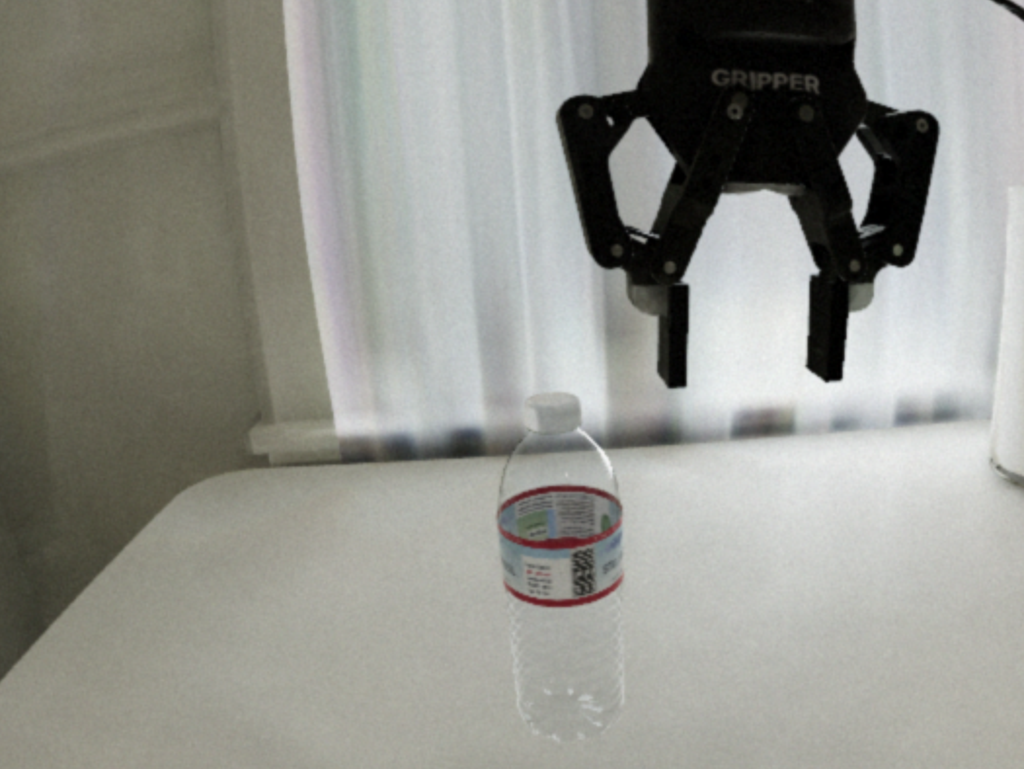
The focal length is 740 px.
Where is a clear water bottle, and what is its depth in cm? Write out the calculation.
Position in the image: (576, 647)
Edges: (503, 583), (621, 583)
Size in pixels = 621 - 503 = 118 px
Physical size ≈ 6.0 cm
Depth = focal length · physical size / size in pixels = 740 · 6.0 / 118 = 37.6 cm
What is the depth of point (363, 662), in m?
0.476
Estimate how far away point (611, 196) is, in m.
0.238
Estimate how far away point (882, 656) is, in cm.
42.5
